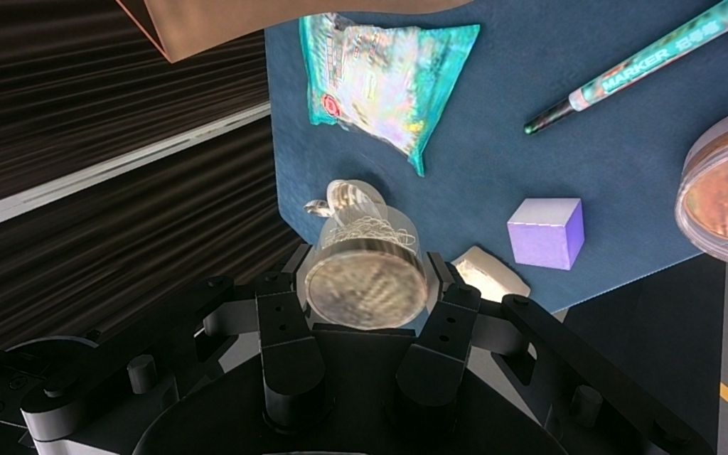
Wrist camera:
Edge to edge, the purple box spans 7.1 cm.
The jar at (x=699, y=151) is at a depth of 18.4 cm.
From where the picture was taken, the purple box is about 26.7 cm away.
